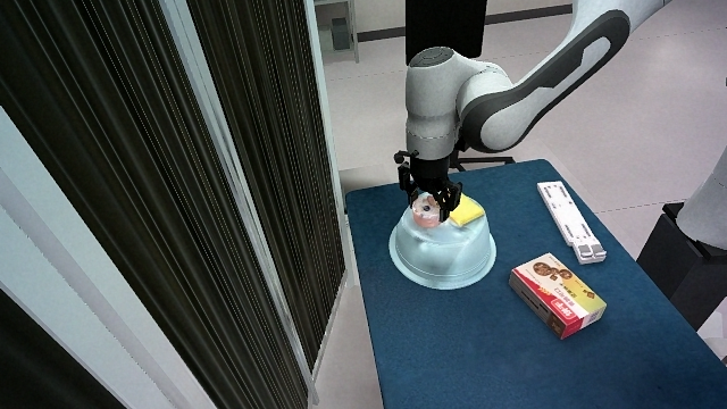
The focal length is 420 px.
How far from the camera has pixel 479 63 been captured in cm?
68.1

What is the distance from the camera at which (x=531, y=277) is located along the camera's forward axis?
84.1 centimetres

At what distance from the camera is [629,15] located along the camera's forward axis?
557 millimetres

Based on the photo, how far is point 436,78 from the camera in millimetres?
649

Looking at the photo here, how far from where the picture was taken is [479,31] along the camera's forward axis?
6.767 ft

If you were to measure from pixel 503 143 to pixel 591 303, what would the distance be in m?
0.392

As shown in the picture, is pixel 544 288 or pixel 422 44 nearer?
pixel 544 288

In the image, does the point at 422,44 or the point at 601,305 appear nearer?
the point at 601,305

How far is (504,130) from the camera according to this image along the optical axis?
0.606 metres

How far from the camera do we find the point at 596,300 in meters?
0.791

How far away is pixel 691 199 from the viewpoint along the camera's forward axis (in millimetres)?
959

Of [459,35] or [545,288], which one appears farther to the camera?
[459,35]

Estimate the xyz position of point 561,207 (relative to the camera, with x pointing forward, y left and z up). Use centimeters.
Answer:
(103.1, -49.1, -0.7)

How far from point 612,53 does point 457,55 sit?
21.5 centimetres

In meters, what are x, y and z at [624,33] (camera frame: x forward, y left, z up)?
(0.556, -0.348, 0.228)

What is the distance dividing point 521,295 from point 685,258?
16.70 inches

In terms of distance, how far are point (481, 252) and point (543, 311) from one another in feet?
0.547

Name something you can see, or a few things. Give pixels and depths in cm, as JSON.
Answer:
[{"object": "light blue upturned basin", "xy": [419, 249], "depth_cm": 88.7}, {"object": "white folding stand", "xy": [571, 215], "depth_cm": 100.8}, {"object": "round toy cake", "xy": [422, 210], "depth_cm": 86.2}]
